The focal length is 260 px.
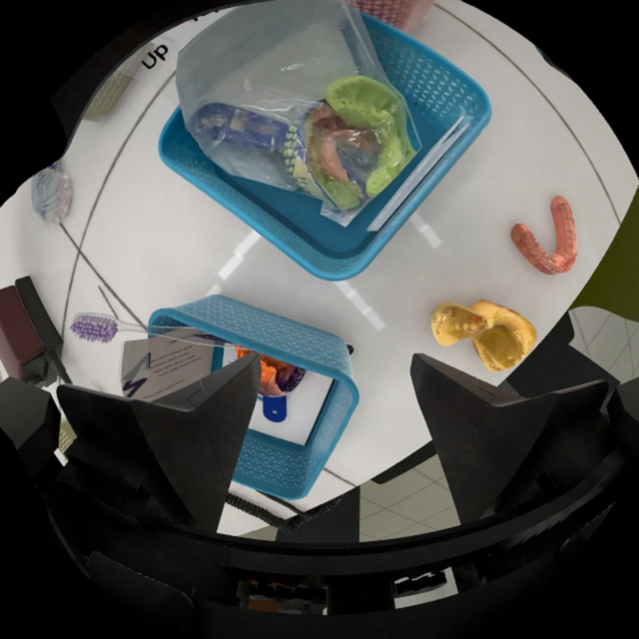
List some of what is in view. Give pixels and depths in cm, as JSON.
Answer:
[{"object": "yellow dental mold", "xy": [451, 322], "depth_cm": 16.5}, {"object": "toothbrush", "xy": [86, 322], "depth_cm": 12.1}, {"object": "blue basket", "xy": [250, 328], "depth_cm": 16.4}, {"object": "pink denture", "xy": [541, 262], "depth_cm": 15.3}]

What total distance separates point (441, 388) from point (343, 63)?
0.157 metres

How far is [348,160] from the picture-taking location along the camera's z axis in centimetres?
12.6

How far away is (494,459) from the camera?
0.170 ft

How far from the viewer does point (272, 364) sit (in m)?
0.215

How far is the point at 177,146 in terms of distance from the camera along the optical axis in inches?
4.85

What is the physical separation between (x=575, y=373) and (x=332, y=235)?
17.65 inches

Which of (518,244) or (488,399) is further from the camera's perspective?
(518,244)

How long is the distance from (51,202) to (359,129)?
1.207 feet

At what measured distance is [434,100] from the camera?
4.70 inches

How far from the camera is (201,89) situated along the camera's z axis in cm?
8.4

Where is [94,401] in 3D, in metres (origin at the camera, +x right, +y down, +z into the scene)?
(-0.044, 0.016, 0.036)

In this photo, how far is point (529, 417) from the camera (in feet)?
0.139

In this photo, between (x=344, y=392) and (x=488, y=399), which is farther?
(x=344, y=392)

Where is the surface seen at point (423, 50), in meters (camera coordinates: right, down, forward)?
(0.057, -0.146, 0.079)

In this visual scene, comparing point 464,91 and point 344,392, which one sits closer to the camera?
point 464,91

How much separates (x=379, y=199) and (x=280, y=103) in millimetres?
96

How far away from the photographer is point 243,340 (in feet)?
0.470
